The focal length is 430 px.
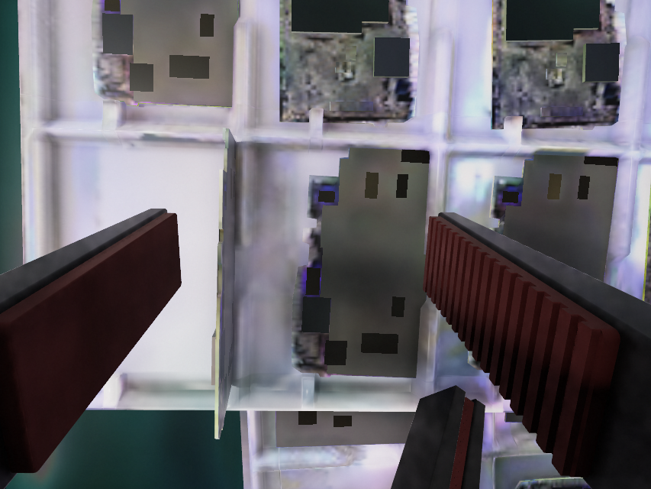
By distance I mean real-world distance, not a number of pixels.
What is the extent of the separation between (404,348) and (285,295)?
0.178ft

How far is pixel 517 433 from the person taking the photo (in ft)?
0.669

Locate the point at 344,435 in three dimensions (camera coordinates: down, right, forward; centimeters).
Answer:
(8.6, 0.8, 19.4)

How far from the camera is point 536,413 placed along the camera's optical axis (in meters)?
0.065

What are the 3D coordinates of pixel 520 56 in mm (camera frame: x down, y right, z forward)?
(-75, 78, 175)

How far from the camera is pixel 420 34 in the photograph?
0.565 feet

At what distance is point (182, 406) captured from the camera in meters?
0.169

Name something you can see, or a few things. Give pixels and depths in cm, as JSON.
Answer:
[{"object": "circuit board", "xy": [220, 343], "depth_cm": 12.4}]

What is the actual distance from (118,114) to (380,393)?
15.4 centimetres

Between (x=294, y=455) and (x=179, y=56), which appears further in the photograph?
(x=294, y=455)

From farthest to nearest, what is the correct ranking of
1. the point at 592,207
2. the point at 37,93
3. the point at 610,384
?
the point at 592,207 → the point at 37,93 → the point at 610,384

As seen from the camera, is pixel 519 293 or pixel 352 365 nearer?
pixel 519 293

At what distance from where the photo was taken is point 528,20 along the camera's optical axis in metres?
0.172

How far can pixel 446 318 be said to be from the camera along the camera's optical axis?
0.337 feet

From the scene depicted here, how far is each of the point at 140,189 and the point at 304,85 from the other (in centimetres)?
7.7

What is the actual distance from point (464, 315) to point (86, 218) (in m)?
0.147

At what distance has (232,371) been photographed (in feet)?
0.556

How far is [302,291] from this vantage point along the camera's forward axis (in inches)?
6.84
